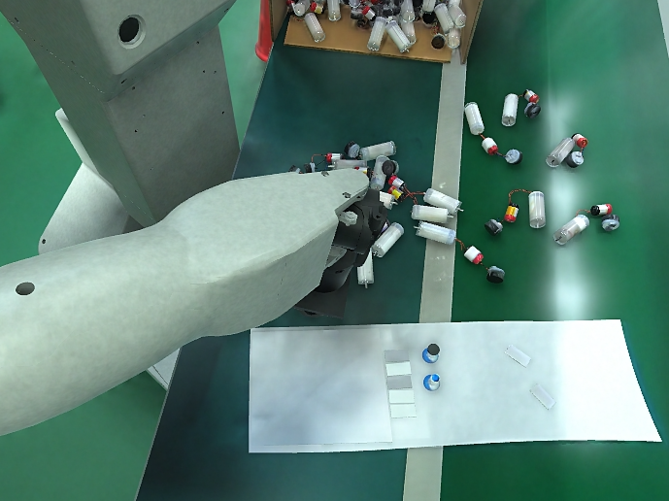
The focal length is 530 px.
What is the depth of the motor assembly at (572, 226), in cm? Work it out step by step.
Real size ≈ 5.3 cm
Endpoints: (556, 242), (585, 216)
Size in the image = sqrt((585 - 556)^2 + (242 - 216)^2) = 39 px
Depth = focal length * real size / size in the image = 530 * 5.3 / 39 = 72.0 cm
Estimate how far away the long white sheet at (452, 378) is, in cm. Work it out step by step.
Real size ≈ 15.0 cm
Endpoints: (451, 322), (455, 444)
Size in the image = sqrt((455 - 451)^2 + (444 - 322)^2) = 122 px
Depth = focal length * real size / size in the image = 530 * 15.0 / 122 = 65.2 cm
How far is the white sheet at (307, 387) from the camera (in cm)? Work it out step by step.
Real size ≈ 16.1 cm
Endpoints: (252, 389), (385, 385)
Size in the image = sqrt((385 - 252)^2 + (389 - 385)^2) = 133 px
Depth = focal length * real size / size in the image = 530 * 16.1 / 133 = 64.2 cm
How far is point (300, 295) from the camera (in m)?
0.461
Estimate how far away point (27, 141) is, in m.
1.788
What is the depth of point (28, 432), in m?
1.345
